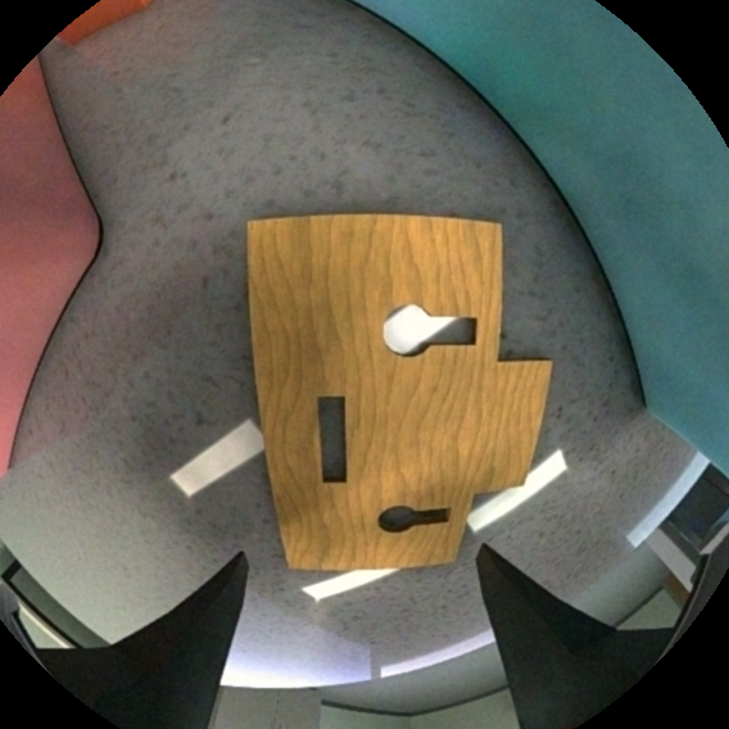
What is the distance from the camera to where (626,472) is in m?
0.110

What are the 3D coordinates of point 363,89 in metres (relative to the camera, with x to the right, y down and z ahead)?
(0.001, -0.085, 0.065)

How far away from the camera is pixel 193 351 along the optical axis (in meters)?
0.084

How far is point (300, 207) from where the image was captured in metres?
0.075

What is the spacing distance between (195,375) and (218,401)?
1.1 cm

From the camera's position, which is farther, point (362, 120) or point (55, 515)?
point (55, 515)

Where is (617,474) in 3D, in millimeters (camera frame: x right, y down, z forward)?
(133, 57, 110)

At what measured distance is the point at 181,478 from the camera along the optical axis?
0.097 metres

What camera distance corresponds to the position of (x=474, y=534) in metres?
0.110

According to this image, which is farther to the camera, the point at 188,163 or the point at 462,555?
the point at 462,555

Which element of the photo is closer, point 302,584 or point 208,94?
point 208,94

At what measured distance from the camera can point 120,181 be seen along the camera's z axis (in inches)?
2.60

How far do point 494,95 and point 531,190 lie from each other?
33mm

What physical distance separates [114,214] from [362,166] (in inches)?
3.43

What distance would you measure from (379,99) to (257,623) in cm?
26.0

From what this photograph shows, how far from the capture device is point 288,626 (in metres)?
0.129

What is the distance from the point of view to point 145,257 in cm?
7.5
